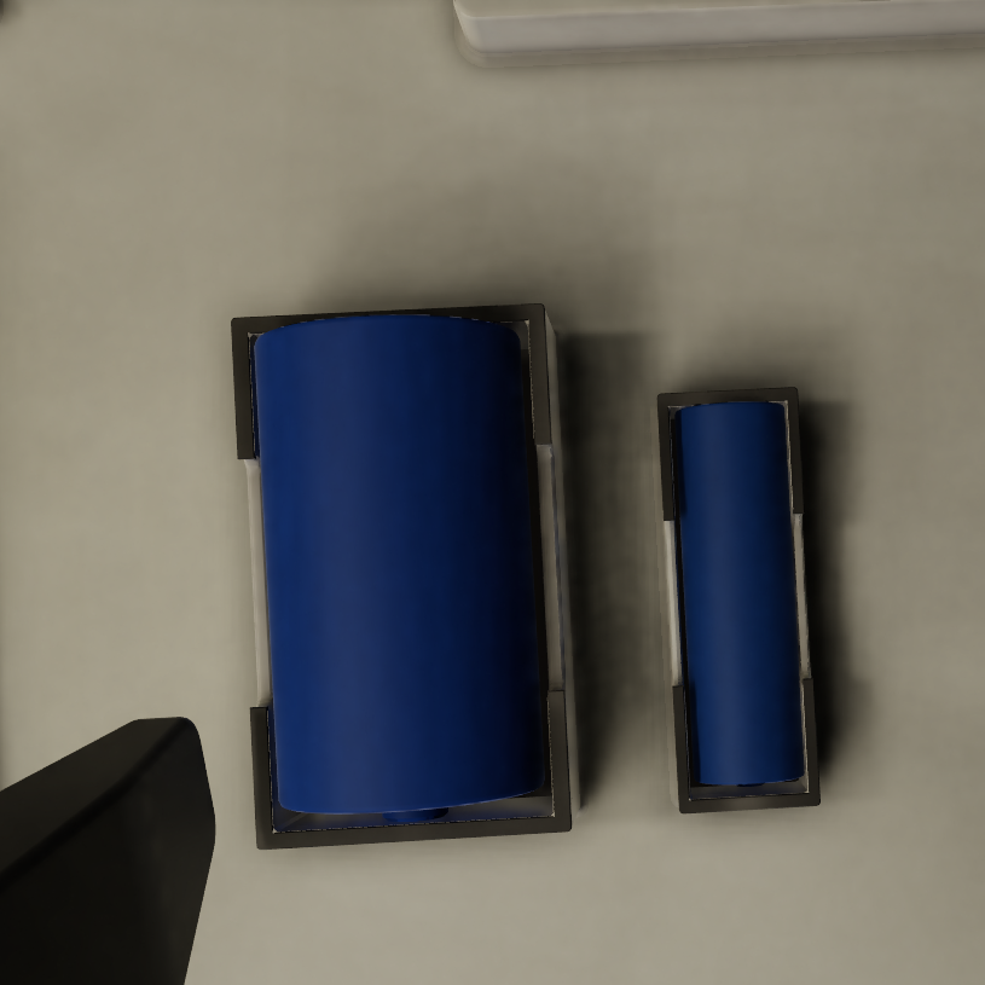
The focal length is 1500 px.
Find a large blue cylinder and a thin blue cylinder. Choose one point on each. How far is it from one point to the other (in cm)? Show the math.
Large blue cylinder: at (392, 471), depth: about 17.3 cm
Thin blue cylinder: at (751, 562), depth: about 19.2 cm
Gap across the image: about 4.3 cm
Depth gap = 19.2 - 17.3 = 1.9 cm
Distance = sqrt(gap across the image^2 + depth gap^2) = sqrt(4.3^2 + 1.9^2) = 4.7 cm
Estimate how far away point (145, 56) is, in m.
0.21
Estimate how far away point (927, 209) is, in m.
0.21
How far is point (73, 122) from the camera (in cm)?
20.5
